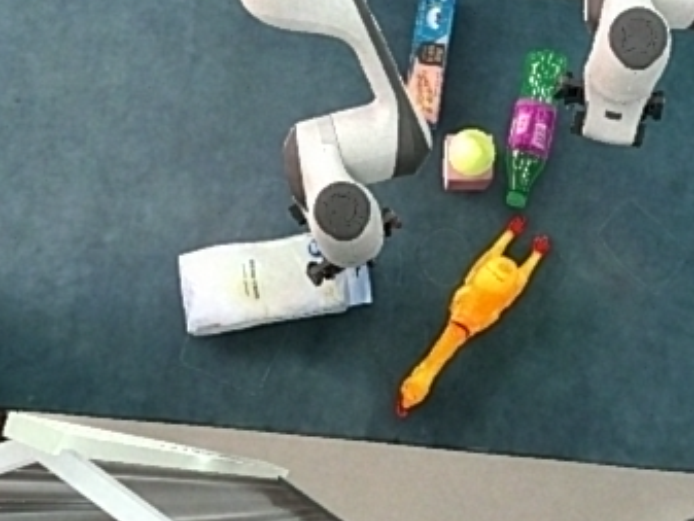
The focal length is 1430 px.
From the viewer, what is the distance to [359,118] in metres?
1.755

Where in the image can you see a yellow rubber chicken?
[484, 279]

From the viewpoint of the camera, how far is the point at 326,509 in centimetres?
272.6

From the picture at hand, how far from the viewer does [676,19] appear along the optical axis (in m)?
1.668

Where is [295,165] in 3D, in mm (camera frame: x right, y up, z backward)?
(-63, 116, -1753)

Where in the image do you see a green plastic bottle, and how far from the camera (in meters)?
(538, 124), 2.132 meters

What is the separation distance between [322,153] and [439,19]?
0.534 m

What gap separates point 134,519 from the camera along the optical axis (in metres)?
1.210

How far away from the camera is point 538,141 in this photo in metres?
2.132

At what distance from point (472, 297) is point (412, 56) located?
1.260 feet

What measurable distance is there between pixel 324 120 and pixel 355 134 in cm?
4.8

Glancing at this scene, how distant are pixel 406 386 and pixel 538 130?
43.0cm

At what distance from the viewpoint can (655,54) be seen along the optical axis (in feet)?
5.270

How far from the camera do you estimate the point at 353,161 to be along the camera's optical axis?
1.747 meters

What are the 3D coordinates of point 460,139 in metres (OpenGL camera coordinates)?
(0.165, 0.177, -2.069)

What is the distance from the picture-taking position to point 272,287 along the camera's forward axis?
209.8 centimetres
